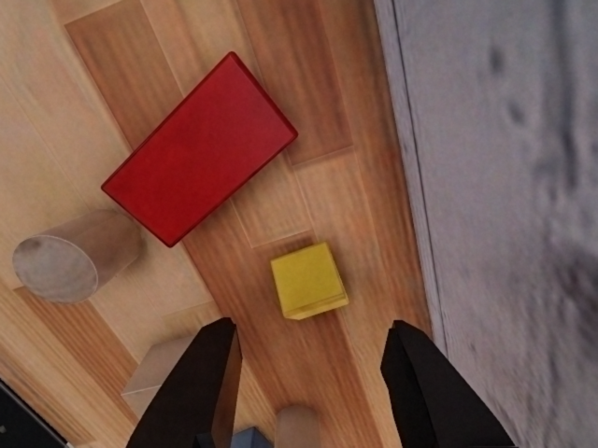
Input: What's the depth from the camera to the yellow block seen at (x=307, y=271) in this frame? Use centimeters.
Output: 11.8 cm.
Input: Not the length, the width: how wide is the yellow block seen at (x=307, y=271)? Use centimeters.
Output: 2.9 cm.
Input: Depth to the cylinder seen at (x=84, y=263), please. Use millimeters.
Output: 90 mm.
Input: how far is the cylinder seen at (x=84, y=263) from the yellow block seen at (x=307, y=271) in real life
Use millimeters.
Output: 85 mm.
